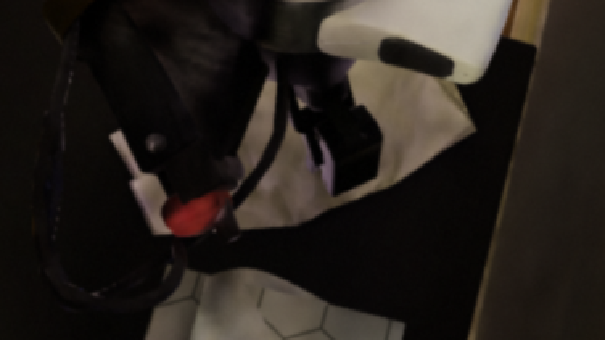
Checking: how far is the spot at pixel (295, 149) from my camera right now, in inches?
20.3
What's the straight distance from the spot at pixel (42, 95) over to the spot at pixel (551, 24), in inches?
30.3
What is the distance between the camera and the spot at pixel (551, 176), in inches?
35.1
